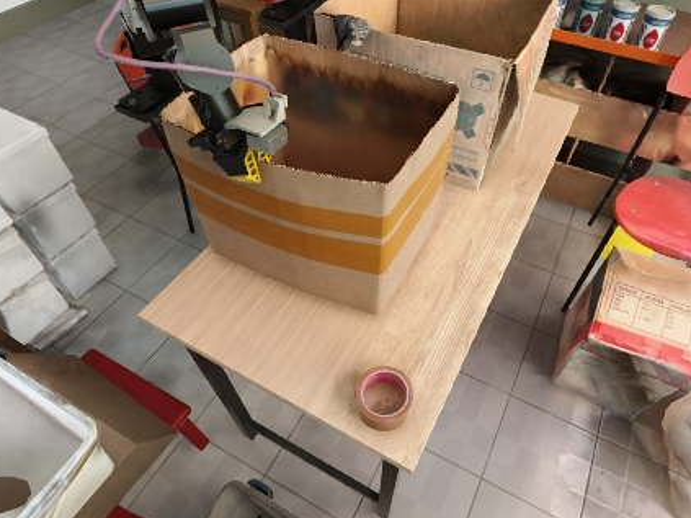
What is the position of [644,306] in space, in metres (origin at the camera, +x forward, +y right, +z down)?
(1.220, 0.859, 0.136)

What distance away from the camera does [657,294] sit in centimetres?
122.5

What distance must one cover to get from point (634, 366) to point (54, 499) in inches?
53.74

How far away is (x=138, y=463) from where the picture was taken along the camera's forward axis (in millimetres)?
1147

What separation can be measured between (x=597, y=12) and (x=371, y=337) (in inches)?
57.27

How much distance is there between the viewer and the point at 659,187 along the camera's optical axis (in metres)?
1.543

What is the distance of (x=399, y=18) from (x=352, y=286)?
0.927m

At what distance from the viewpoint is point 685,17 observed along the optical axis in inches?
64.79

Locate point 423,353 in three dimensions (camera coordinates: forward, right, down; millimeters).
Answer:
(831, 151, 177)

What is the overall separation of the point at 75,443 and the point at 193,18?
38.38 inches

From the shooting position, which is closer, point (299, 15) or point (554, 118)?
point (299, 15)

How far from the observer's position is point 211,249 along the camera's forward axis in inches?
39.80

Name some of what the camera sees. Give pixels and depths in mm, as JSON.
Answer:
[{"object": "cylindrical can", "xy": [654, 22], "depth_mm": 1411}, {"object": "red seat", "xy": [690, 213], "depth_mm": 1451}, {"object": "cardboard box", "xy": [605, 358], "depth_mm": 1258}]

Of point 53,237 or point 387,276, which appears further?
point 53,237

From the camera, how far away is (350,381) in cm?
80.4

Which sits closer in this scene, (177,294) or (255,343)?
(255,343)

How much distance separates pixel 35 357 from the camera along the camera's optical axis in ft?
3.985

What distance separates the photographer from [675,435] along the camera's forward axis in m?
1.334
